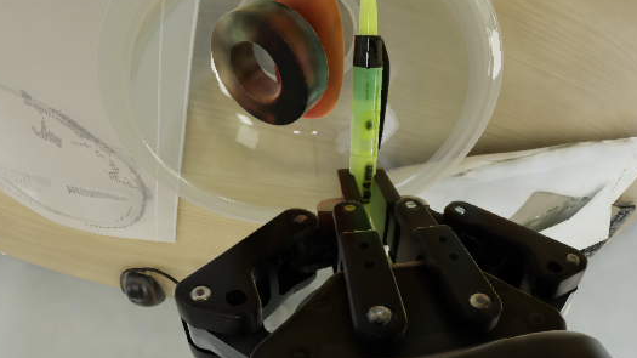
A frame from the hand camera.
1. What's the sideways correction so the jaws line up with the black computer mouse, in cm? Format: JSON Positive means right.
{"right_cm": -24.9}
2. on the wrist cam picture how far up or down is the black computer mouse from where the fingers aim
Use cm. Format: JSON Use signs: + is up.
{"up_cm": -28.8}
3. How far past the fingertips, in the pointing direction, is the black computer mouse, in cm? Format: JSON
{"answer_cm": 20.3}
